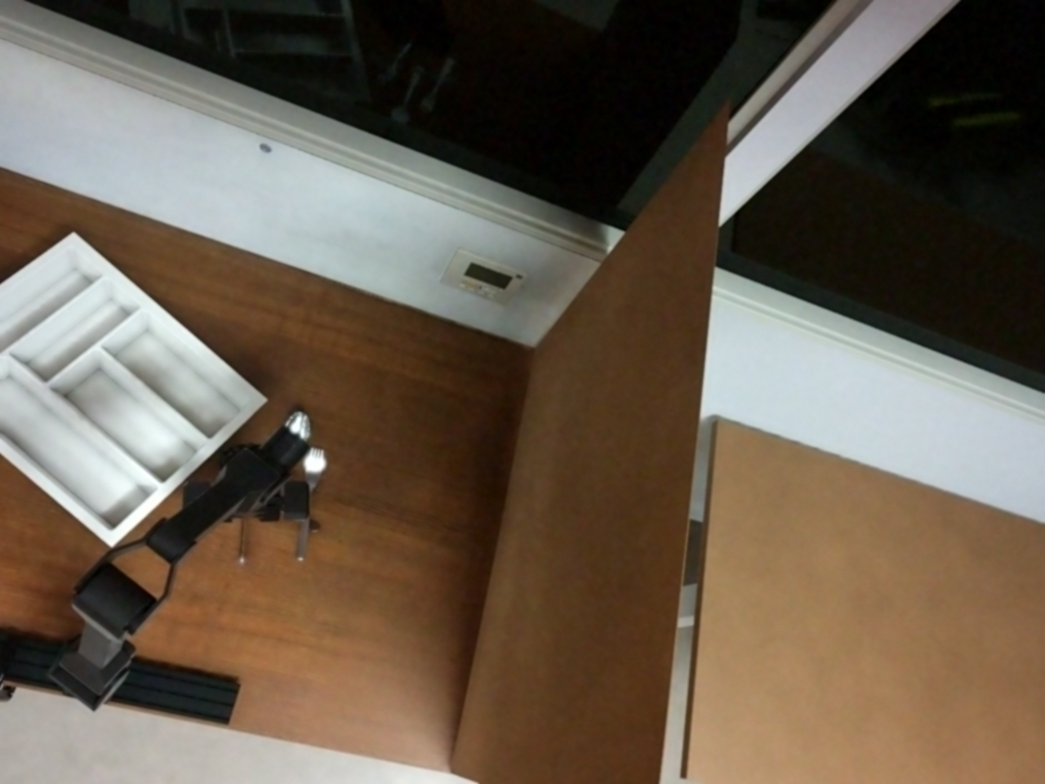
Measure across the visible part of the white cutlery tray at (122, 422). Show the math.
Physical span ≈ 33.4 cm
Edges: (22, 471), (162, 309)
Span in the image = √((162 - 22)² + (471 - 309)²) = 214 px
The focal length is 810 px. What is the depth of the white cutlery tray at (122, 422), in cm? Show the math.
Depth = focal length × physical span / span in the image = 810 × 33.4 / 214 = 126.4 cm
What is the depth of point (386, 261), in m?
1.47
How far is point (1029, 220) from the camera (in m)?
1.15
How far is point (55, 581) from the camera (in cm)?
124.7
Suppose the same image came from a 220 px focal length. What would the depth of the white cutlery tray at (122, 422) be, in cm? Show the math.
Depth = focal length × physical span / span in the image = 220 × 33.4 / 214 = 34.3 cm
